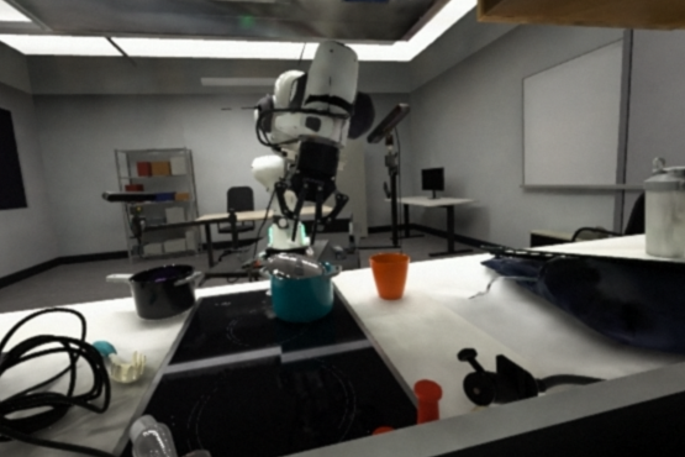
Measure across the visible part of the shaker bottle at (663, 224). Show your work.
True size ≈ 22.2 cm
Endpoints: (657, 256), (675, 166)
Size in pixels = √((675 - 657)² + (256 - 166)²) = 92 px
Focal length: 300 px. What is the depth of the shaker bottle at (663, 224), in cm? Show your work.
Depth = focal length × true size / size in pixels = 300 × 22.2 / 92 = 72.4 cm
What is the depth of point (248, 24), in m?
0.620
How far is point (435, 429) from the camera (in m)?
0.168
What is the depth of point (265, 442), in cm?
27.8
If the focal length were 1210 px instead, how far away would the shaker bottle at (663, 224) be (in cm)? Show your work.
Depth = focal length × true size / size in pixels = 1210 × 22.2 / 92 = 292.0 cm
